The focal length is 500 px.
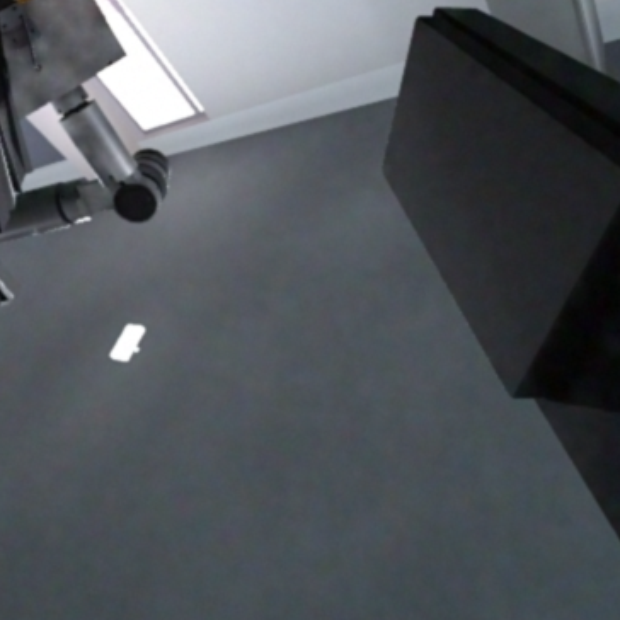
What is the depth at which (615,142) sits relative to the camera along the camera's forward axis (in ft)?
0.14

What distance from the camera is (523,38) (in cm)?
6.0

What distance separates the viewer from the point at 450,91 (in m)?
0.06

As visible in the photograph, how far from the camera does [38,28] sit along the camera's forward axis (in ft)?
1.19

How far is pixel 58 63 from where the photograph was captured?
1.260 ft

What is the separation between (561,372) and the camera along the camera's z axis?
5.5 centimetres

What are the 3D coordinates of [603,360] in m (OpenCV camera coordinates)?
(0.024, 0.002, 0.050)

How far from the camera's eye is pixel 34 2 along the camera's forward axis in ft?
1.15

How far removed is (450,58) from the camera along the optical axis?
0.199 feet

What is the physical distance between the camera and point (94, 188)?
52.0 centimetres
